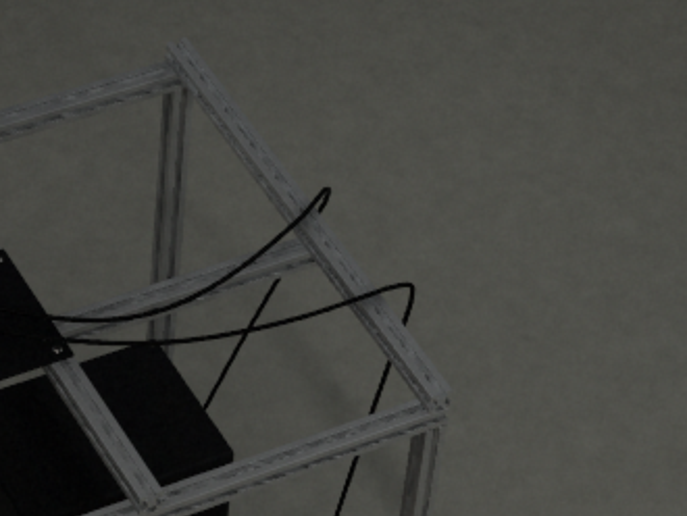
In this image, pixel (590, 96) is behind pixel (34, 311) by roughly 1.27 metres.
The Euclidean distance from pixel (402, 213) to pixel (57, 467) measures 0.87 metres.
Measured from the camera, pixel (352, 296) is 2.93 metres away.
